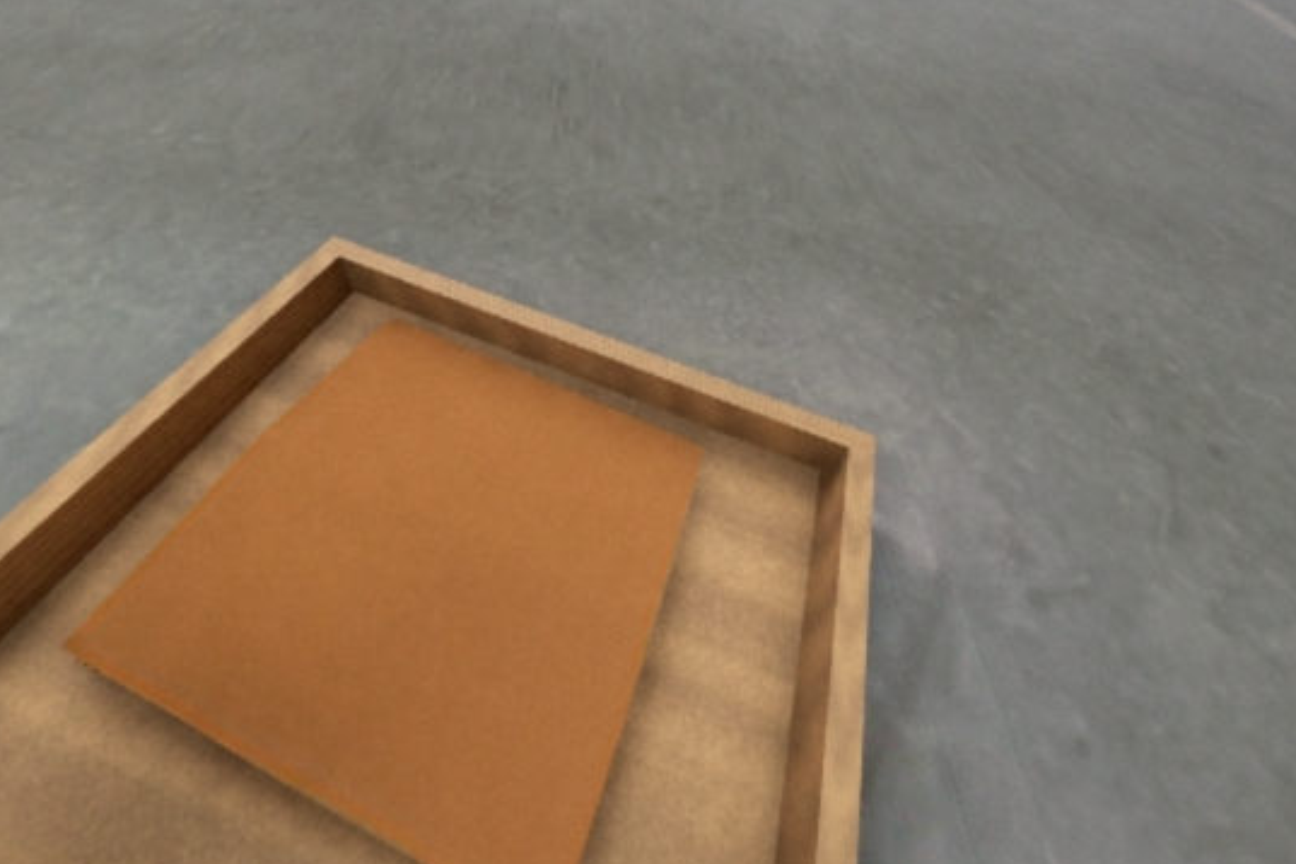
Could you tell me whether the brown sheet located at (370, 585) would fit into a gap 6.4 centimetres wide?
no

